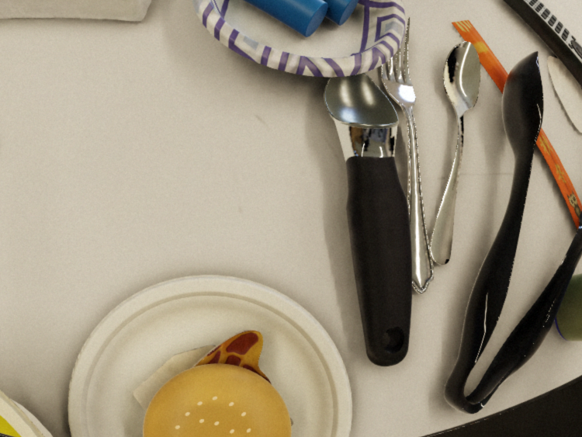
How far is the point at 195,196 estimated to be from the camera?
0.692ft

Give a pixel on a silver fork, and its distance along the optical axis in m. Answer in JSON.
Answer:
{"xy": [403, 89], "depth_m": 0.254}

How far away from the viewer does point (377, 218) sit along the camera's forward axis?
20.0 cm

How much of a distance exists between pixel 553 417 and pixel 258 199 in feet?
0.637

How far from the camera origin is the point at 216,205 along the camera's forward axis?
21.2 centimetres

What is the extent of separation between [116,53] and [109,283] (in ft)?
0.516

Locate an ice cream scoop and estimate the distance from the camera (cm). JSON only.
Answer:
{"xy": [382, 261], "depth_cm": 19.7}

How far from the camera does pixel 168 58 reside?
23.1cm

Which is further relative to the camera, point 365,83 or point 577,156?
point 577,156

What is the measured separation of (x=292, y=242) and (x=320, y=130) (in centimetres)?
7.5

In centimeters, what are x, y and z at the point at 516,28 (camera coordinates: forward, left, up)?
(31.5, -24.3, 18.9)

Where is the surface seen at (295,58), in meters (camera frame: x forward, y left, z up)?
(0.203, -0.005, 0.090)

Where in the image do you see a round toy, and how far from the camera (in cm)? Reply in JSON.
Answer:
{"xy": [206, 410], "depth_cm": 14.9}

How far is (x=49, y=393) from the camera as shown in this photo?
0.166 m

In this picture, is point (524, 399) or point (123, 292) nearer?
point (123, 292)

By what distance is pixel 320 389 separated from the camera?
18.8 centimetres

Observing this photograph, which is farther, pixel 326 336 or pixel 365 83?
pixel 365 83

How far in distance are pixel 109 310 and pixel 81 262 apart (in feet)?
0.105

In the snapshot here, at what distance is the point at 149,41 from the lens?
23.2 cm

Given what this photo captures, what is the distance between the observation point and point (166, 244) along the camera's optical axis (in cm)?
20.1
